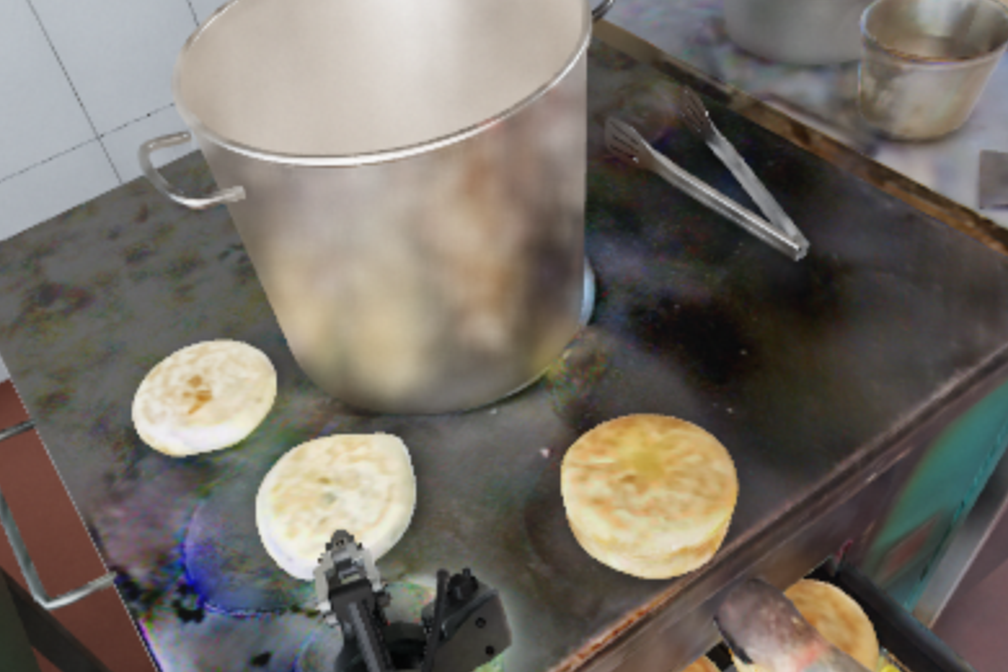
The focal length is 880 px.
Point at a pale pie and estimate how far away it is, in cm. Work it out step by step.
Pixel: (290, 531)
Edge pixels: (258, 524), (415, 480)
Size in pixels = √((415 - 258)² + (524 - 480)²) = 163 px
True size ≈ 12.0 cm
Distance = focal length × true size / size in pixels = 880 × 12.0 / 163 = 64.8 cm
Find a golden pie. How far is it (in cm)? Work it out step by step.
Pixel: (660, 500)
Edge pixels: (560, 487), (735, 487)
Size in pixels = 735 - 560 = 175 px
True size ≈ 11.7 cm
Distance = focal length × true size / size in pixels = 880 × 11.7 / 175 = 58.8 cm
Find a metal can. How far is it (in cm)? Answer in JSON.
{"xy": [960, 47], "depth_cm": 91.8}
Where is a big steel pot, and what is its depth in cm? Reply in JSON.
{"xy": [414, 277], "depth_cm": 60.2}
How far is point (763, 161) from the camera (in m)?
0.874
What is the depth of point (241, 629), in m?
0.624
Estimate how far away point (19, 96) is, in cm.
179.2
